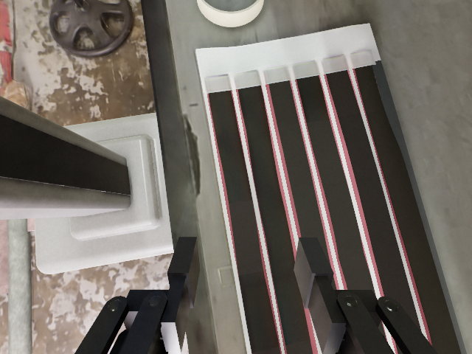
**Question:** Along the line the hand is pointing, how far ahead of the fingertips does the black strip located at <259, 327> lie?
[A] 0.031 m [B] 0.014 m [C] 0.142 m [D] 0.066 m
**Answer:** D

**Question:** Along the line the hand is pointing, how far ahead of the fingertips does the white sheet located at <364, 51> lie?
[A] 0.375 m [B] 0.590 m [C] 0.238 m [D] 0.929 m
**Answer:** C

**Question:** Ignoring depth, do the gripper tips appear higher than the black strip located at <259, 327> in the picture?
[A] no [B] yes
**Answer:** B

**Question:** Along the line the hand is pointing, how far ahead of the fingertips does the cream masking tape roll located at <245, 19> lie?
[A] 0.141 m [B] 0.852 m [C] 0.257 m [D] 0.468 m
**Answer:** C

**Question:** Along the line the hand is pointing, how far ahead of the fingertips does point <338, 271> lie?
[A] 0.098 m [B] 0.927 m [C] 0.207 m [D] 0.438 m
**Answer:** A

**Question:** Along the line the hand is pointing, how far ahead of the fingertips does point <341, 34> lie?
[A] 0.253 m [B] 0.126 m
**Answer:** A

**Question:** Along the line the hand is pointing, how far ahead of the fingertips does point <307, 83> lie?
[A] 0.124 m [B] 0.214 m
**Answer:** B

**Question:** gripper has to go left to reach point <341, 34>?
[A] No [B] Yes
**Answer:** A

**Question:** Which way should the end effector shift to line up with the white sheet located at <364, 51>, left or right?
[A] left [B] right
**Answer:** B

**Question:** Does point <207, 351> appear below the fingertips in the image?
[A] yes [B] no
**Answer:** A

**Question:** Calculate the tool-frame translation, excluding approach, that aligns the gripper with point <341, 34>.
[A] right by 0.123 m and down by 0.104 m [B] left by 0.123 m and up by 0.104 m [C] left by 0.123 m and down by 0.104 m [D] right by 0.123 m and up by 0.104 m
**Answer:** D

